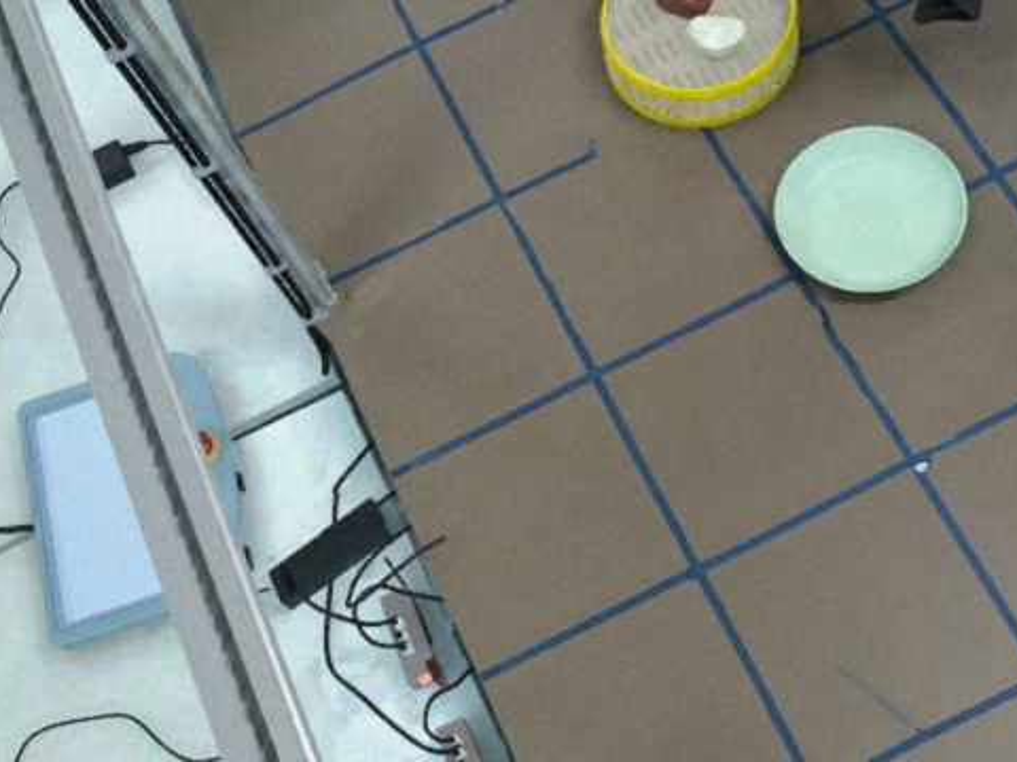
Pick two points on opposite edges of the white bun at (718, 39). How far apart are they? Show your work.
Actual span: about 6.2 cm
Edge pixels: (689, 39), (745, 39)
Span in the image = 745 - 689 = 56 px
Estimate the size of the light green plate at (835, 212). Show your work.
Actual span: about 19.8 cm
Edge pixels: (775, 209), (968, 209)
Span in the image = 968 - 775 = 193 px
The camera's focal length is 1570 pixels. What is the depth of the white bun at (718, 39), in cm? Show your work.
Depth = focal length * actual span / span in the image = 1570 * 6.2 / 56 = 173.8 cm
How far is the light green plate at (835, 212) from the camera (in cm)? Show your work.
Depth = focal length * actual span / span in the image = 1570 * 19.8 / 193 = 161.1 cm
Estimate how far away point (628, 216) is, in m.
1.723
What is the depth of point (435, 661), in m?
1.618
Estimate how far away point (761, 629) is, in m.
1.519
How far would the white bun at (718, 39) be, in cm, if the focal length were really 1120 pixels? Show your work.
Depth = focal length * actual span / span in the image = 1120 * 6.2 / 56 = 124.0 cm
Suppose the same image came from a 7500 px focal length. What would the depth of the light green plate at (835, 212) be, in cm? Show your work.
Depth = focal length * actual span / span in the image = 7500 * 19.8 / 193 = 769.4 cm
